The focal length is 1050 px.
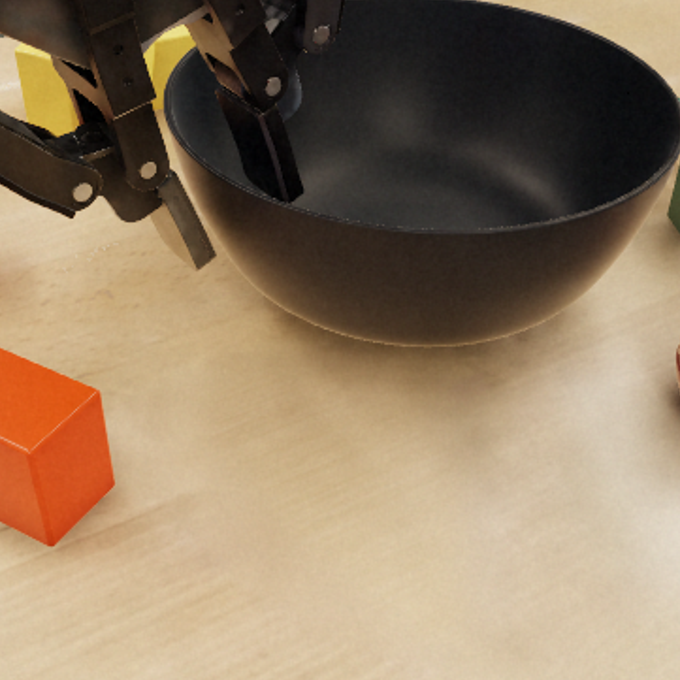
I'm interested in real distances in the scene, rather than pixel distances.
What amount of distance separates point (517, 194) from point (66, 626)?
23.9 centimetres

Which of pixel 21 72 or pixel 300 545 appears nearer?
pixel 300 545

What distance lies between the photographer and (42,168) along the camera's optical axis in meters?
0.261

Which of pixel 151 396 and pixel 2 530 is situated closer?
pixel 2 530

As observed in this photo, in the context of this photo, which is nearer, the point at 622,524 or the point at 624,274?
the point at 622,524

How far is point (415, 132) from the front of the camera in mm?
430

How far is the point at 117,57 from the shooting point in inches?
9.92

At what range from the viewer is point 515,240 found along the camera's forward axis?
28.7cm

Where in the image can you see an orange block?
[49, 422]

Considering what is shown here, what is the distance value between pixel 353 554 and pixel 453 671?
43 millimetres

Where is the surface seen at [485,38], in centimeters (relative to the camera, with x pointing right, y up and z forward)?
(5.7, 11.9, 41.5)

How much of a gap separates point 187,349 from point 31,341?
5.1 cm

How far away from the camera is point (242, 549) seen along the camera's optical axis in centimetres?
28.1

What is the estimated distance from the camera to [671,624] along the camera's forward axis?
264 mm

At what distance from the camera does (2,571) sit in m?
0.275

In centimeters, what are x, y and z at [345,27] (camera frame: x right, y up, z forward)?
(0.2, 12.3, 41.4)

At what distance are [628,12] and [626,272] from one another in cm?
25.5

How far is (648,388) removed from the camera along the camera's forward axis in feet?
1.095
